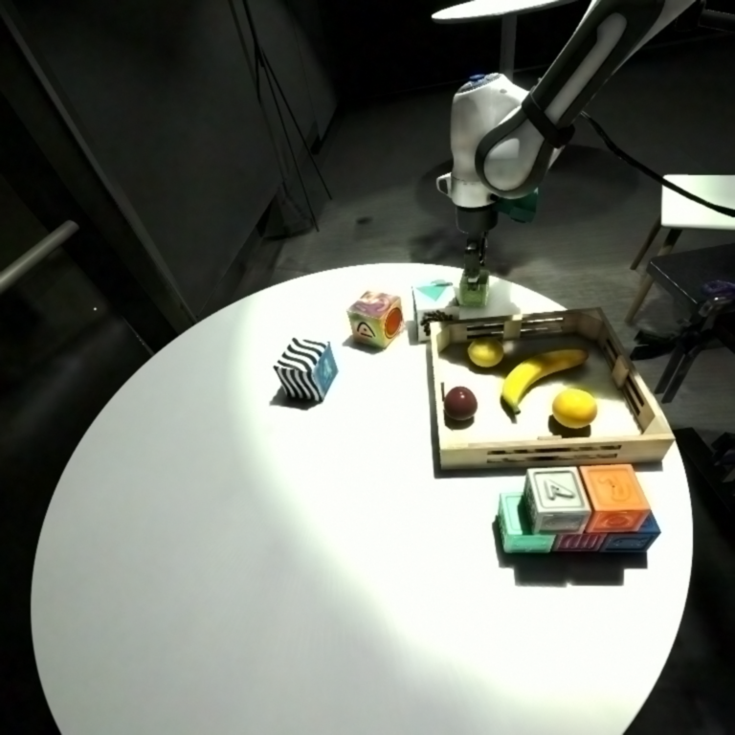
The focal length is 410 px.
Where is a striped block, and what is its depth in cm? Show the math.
Position in the image: (308, 363)
Edges: (300, 398), (310, 340)
Span in the image = √((310 - 300)² + (398 - 340)²) = 59 px
True span ≈ 10.6 cm
Distance from the camera = focal length × true span / span in the image = 410 × 10.6 / 59 = 73.7 cm
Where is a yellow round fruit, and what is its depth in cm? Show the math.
Position in the image: (572, 411)
Edges: (575, 389), (575, 427)
Span in the image = 427 - 389 = 38 px
True span ≈ 5.4 cm
Distance from the camera = focal length × true span / span in the image = 410 × 5.4 / 38 = 58.3 cm
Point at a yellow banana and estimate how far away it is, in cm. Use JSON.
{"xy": [543, 365], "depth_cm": 66.2}
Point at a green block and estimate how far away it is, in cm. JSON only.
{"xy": [517, 535], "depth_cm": 47.0}
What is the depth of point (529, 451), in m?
0.563
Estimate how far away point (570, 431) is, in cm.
60.6
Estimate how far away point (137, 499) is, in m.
0.654
